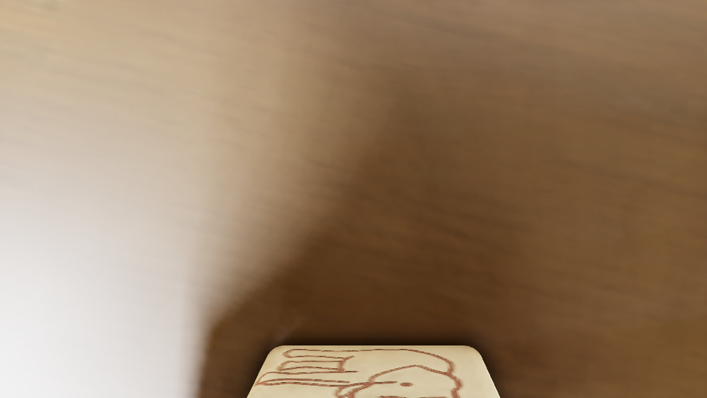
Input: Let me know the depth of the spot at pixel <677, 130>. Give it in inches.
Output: 4.1
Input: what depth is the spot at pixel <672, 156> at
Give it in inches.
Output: 4.2
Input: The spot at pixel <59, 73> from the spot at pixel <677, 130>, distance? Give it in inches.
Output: 3.3
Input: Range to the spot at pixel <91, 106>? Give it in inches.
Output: 4.2
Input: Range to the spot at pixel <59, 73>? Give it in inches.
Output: 4.2
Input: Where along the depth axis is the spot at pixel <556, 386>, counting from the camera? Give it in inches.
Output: 4.3
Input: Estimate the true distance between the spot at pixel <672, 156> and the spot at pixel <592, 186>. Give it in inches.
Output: 0.4
